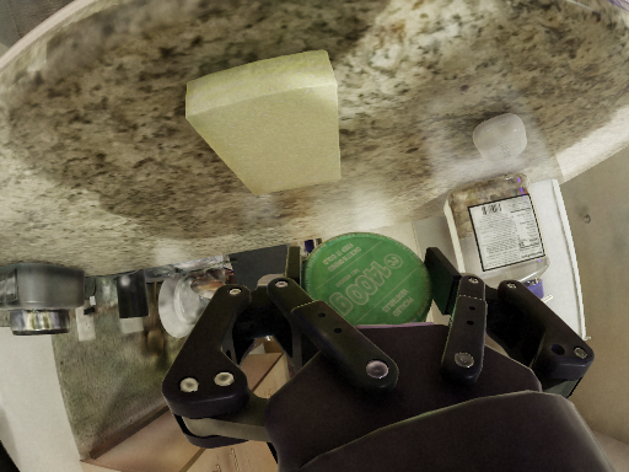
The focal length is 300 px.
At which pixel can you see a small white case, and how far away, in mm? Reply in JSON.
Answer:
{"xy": [494, 143], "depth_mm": 189}

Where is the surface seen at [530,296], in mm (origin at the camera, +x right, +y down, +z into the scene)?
(91, 26, 103)

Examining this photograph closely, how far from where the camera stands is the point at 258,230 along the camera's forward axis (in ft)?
1.377

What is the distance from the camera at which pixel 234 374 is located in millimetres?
74

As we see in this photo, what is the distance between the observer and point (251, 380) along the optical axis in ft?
4.248

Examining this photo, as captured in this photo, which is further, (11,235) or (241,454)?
(241,454)

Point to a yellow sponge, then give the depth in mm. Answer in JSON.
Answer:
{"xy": [277, 118], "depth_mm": 130}

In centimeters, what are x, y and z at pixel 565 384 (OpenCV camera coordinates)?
(8.7, 5.1, 6.9)

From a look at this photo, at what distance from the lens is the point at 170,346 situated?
108.6cm

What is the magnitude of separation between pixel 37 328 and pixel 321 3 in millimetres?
572

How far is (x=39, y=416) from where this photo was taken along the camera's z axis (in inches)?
15.45

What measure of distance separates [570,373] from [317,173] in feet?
0.599

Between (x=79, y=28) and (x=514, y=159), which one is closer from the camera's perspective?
(x=79, y=28)

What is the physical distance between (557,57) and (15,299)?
675 mm

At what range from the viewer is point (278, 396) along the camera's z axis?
0.070 m

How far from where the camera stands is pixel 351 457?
38mm

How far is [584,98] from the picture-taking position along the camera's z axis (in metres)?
0.157

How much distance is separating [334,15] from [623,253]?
195.4 centimetres

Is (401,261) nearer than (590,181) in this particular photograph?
Yes
